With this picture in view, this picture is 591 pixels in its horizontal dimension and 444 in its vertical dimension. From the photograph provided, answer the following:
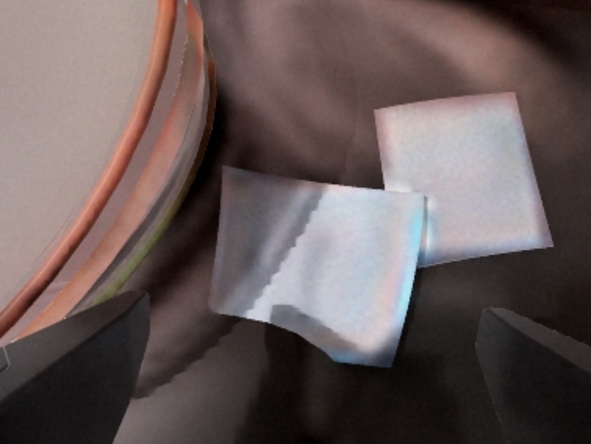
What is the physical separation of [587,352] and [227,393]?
9.4 cm

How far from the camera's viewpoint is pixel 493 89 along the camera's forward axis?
0.537 ft

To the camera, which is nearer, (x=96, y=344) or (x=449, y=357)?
(x=96, y=344)

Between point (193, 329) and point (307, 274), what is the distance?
37mm

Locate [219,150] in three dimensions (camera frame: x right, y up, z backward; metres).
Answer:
(-0.023, 0.022, -0.157)

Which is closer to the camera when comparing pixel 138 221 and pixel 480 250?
pixel 138 221

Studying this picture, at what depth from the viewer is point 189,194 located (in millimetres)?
155

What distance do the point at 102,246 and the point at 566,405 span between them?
3.66 inches

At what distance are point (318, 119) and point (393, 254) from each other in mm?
47

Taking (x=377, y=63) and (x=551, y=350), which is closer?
(x=551, y=350)

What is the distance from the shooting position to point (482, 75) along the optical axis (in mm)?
164

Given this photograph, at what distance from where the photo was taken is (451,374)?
149mm

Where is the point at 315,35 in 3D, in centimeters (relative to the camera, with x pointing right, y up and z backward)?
(0.6, 5.9, -16.5)

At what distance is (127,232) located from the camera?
4.82 inches

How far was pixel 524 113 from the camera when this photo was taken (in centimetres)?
16.3

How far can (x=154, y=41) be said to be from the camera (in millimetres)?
97

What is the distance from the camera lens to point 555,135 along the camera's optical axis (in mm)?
162

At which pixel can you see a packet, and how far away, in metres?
(438, 135), 0.158 metres
